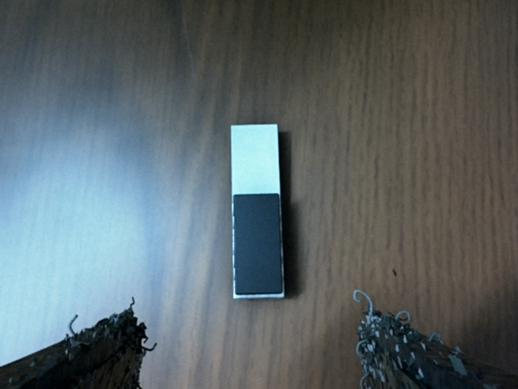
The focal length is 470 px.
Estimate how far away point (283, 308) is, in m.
0.166
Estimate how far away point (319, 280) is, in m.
0.168
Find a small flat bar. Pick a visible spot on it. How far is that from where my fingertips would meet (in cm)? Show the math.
Where the fingertips would meet: at (249, 345), depth ~ 9.3 cm
Small flat bar: at (252, 204), depth ~ 16.2 cm
Forward = object depth - fingertip depth = 16.2 - 9.3 = 6.9 cm
Right of the fingertips ~ 0.0 cm
Down from the fingertips ~ -2.6 cm
Total distance = sqrt(forward**2 + right**2 + down**2) = sqrt(6.9**2 + 0.0**2 + (-2.6)**2) = 7.4 cm
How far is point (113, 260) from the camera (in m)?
0.170
